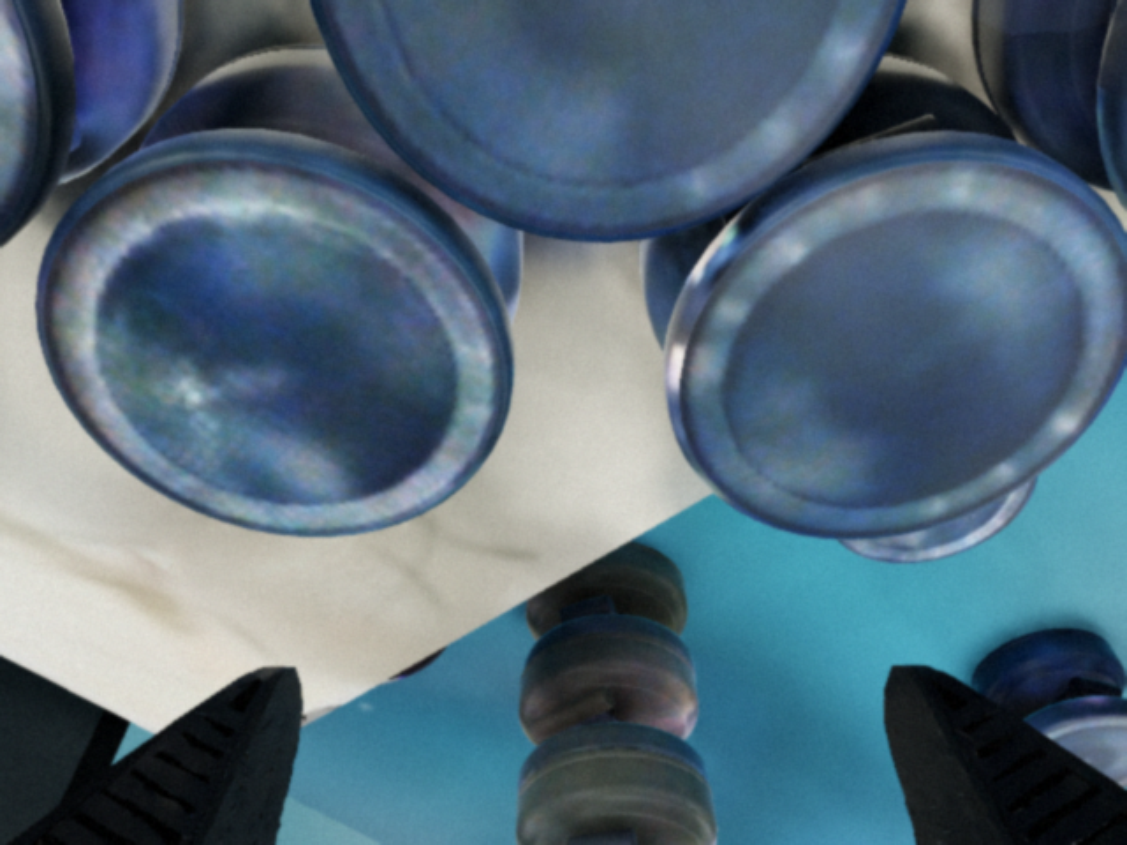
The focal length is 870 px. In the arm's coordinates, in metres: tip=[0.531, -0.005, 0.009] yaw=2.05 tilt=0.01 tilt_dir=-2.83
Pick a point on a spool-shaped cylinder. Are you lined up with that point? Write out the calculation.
Spool-shaped cylinder: pixel (592, 668)
Where the gripper would land: (583, 379)
Offset right in the image ≈ 0.007 m
Offset up in the image ≈ -0.139 m
Image right, in the arm's axes = (cos(yaw), sin(yaw)) = (cos(2.05), sin(2.05)) = (-0.461, 0.887)
Image up, in the arm's axes = (-sin(yaw), cos(yaw)) = (-0.887, -0.461)
Move = offset right · image right + offset up · image up = 0.007 · (-0.461, 0.887) + (-0.139) · (-0.887, -0.461) = (0.120, 0.070) m
New position = tip + move = (0.531, -0.005) + (0.120, 0.070) = (0.651, 0.065) m
Length of the move = √(0.120² + 0.070²) = 0.139 m
Lined up (within 0.02 m)? 0.139 ≥ 0.02, so no
